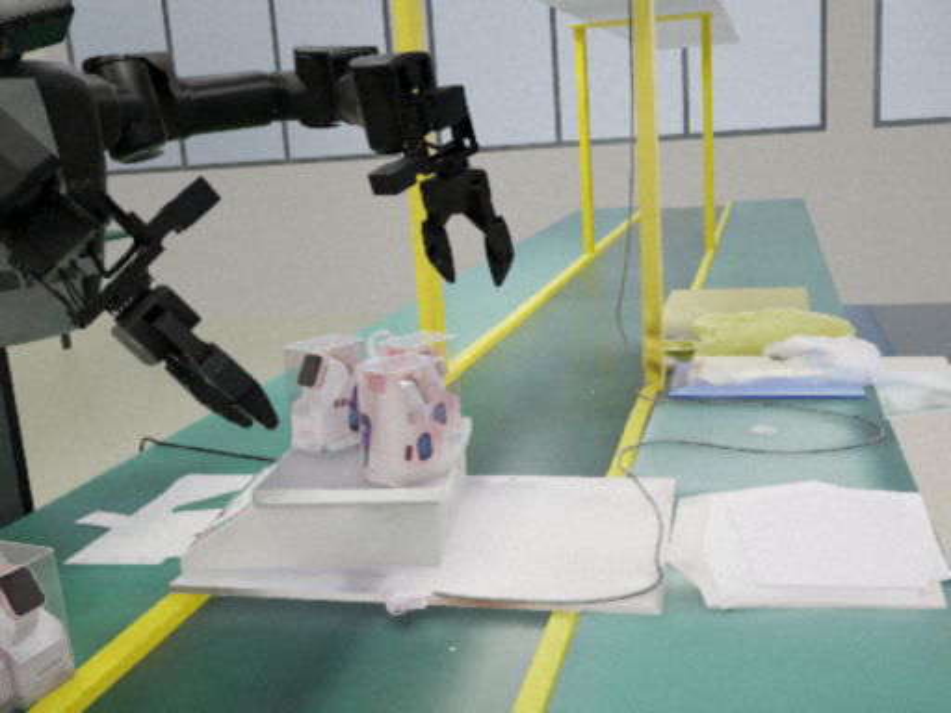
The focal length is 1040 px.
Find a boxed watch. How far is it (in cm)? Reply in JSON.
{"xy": [416, 420], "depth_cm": 115.7}
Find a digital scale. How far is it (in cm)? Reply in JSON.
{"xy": [346, 528], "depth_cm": 116.7}
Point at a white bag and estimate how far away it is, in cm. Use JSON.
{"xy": [797, 350], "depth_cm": 191.3}
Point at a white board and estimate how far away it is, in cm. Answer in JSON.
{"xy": [483, 557], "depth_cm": 118.8}
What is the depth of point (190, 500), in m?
1.469
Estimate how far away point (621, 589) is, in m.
1.083
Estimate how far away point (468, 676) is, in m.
0.984
